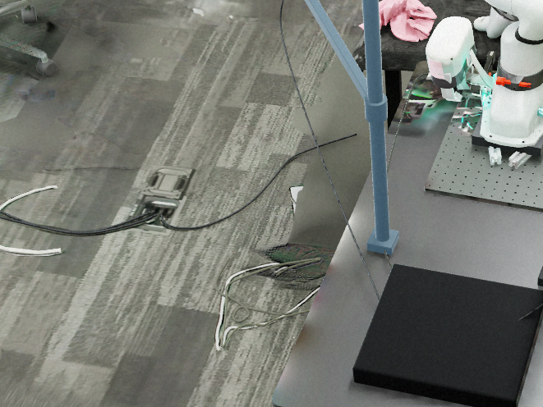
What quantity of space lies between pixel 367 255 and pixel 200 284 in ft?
4.34

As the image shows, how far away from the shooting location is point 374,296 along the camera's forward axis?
3254mm

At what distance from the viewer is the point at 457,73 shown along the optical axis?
356.8 cm

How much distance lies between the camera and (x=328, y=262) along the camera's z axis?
460.3 centimetres

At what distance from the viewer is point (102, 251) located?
186.56 inches

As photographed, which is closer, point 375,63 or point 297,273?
point 375,63

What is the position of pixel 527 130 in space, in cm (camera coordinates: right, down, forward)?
(61.4, -17.4, 347.1)

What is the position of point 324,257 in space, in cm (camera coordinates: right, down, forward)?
(16.7, 17.1, 462.1)

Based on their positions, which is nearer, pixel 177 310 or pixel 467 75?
pixel 467 75

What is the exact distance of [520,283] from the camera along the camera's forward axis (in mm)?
3241

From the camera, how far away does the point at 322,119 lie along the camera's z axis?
16.836 ft

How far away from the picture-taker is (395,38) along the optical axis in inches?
154.97

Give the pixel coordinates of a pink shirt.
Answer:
(388, 6)

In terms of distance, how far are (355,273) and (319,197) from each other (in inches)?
60.38

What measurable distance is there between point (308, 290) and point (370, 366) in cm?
148.5

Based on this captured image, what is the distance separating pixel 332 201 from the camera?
4.81m

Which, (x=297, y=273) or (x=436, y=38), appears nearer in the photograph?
(x=436, y=38)

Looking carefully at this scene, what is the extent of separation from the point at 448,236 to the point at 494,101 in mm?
370
